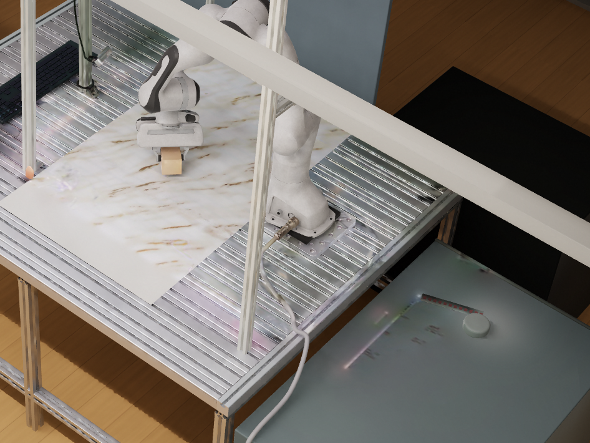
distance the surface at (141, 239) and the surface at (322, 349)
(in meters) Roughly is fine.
0.6 m

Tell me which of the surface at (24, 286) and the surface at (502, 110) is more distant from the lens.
the surface at (502, 110)

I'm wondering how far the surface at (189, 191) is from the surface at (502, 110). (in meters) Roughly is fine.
1.2 m

